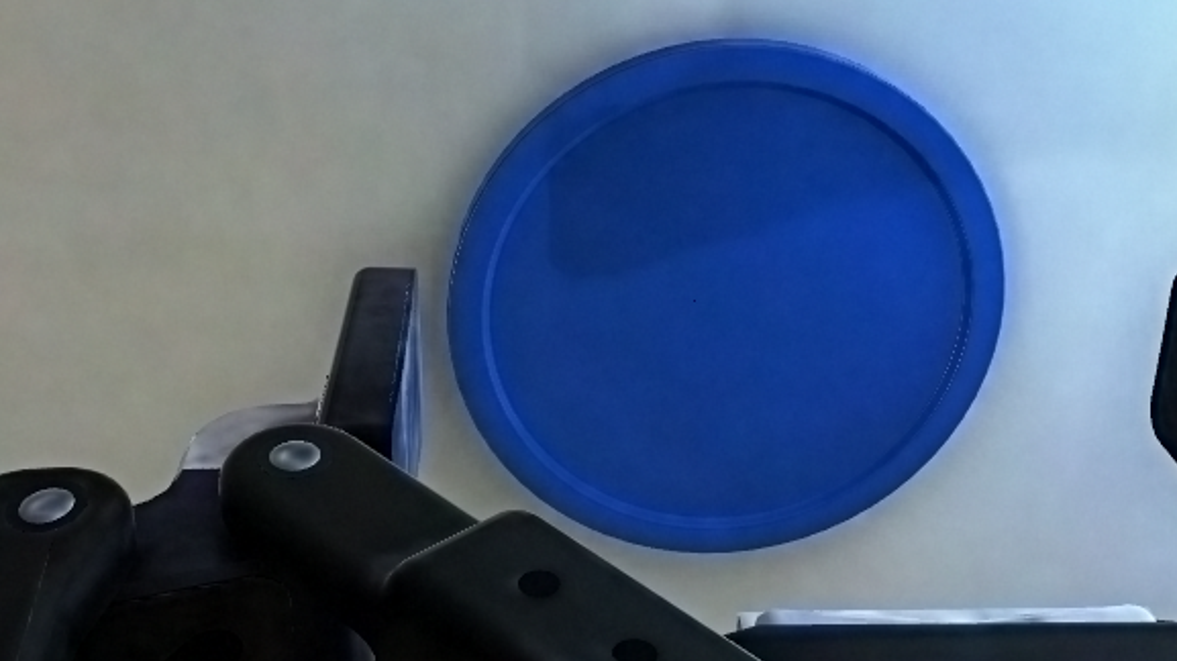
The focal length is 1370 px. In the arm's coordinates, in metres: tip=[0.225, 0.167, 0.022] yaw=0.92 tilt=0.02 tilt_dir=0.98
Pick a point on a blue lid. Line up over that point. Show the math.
Blue lid: pixel (837, 286)
Spot straight below the gripper: (759, 262)
Gap right in the picture ≈ 0.011 m
Gap up in the picture ≈ -0.003 m
Picture right, in the arm's axes = (cos(yaw), sin(yaw)) = (cos(0.92), sin(0.92)) = (0.606, 0.796)
Picture up, in the arm's axes = (-sin(yaw), cos(yaw)) = (-0.796, 0.606)
Move = gap right × picture right + gap up × picture up = 0.011 × (0.606, 0.796) + (-0.003) × (-0.796, 0.606) = (0.009, 0.007) m
New position = tip + move = (0.225, 0.167) + (0.009, 0.007) = (0.234, 0.174) m
Length of the move = √(0.009² + 0.007²) = 0.011 m
Lined up before moving (within 0.02 m)? 0.011 < 0.02, so yes
